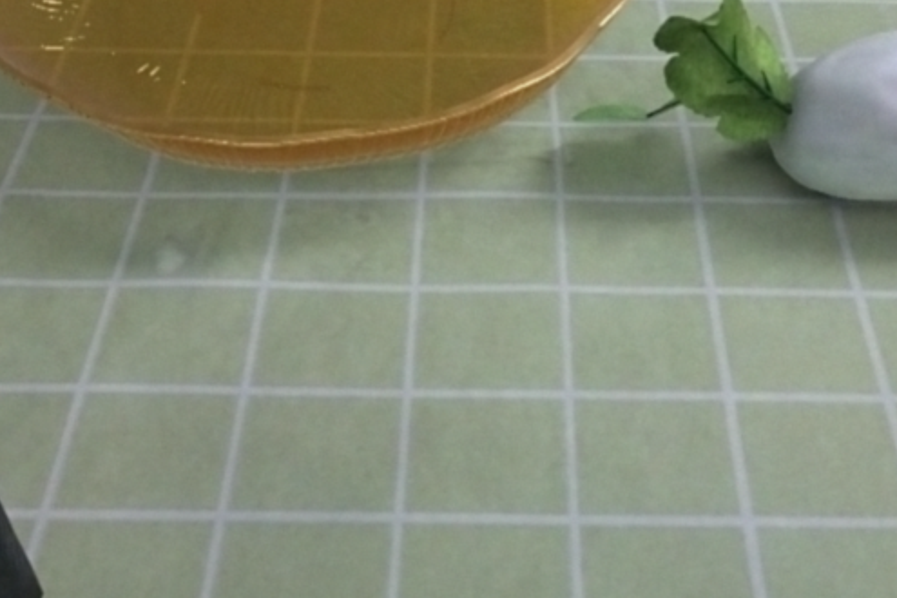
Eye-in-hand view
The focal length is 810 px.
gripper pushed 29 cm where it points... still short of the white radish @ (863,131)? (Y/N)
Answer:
N.
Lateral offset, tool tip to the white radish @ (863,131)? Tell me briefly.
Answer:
Just about 11.2 cm right.
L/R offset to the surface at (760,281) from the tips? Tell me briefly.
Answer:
8.8 cm right, approximately.
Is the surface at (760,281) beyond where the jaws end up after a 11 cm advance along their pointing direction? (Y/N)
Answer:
Y.
